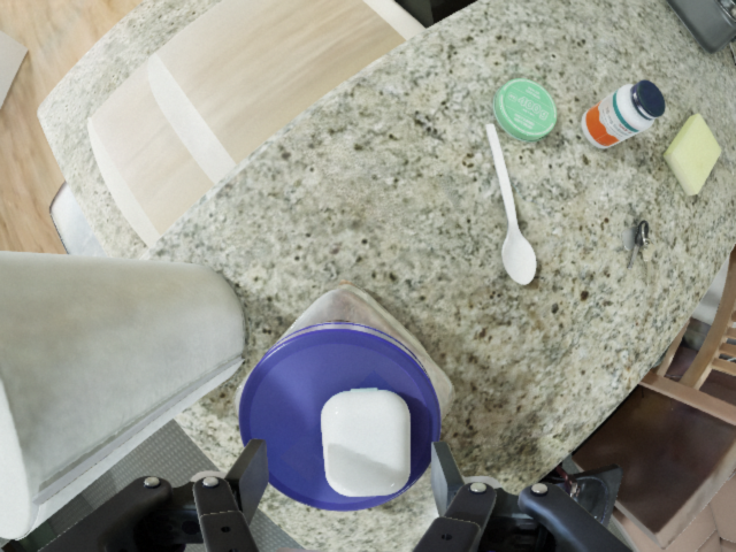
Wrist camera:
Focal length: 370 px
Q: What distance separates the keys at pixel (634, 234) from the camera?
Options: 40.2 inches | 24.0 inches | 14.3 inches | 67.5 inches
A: 14.3 inches
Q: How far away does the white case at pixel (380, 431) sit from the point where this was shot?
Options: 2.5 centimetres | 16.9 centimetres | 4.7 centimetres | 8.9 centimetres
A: 16.9 centimetres
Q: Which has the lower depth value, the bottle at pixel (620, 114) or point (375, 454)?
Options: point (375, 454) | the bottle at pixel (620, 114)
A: point (375, 454)
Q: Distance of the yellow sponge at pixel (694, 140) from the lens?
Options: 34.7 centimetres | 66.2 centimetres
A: 34.7 centimetres
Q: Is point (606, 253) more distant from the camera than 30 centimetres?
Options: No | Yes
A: Yes
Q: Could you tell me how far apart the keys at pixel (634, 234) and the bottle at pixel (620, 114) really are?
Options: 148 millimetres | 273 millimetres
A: 148 millimetres
